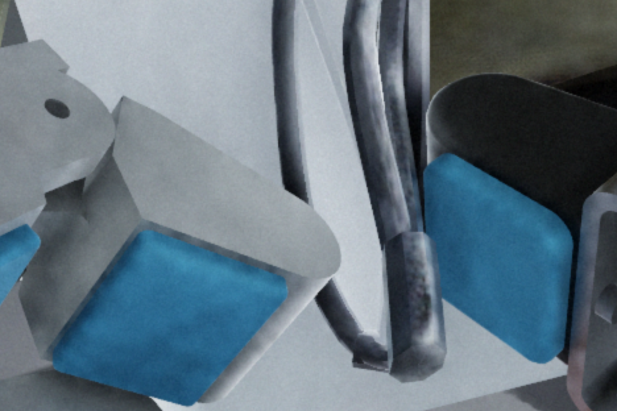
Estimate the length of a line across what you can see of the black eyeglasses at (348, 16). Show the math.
Actual size ≈ 2.2 cm
Edges: (271, 23), (429, 10)
Size in pixels = √((429 - 271)² + (23 - 10)²) = 159 px
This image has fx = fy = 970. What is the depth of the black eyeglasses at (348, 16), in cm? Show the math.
Depth = focal length × actual size / size in pixels = 970 × 2.2 / 159 = 13.4 cm
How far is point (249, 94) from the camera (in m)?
0.213
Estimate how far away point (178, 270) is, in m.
0.101
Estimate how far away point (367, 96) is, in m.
0.102
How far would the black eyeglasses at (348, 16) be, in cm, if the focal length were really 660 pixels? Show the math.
Depth = focal length × actual size / size in pixels = 660 × 2.2 / 159 = 9.1 cm
